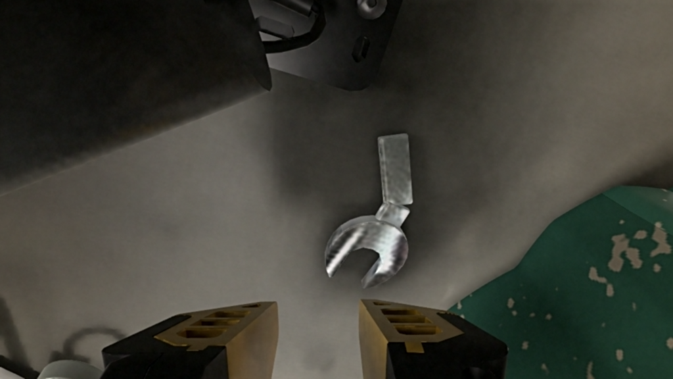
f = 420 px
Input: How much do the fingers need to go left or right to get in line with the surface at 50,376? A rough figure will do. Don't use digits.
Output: Left: fourteen centimetres.
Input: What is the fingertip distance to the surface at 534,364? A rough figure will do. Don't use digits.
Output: Twelve centimetres.
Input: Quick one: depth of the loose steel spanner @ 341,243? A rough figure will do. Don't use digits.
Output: Twenty-two centimetres.
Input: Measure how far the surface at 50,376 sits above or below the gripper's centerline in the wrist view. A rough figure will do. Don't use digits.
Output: Down: six centimetres.
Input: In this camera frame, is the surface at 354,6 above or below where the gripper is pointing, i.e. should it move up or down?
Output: Up.
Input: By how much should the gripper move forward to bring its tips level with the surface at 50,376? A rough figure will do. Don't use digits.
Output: Four centimetres.
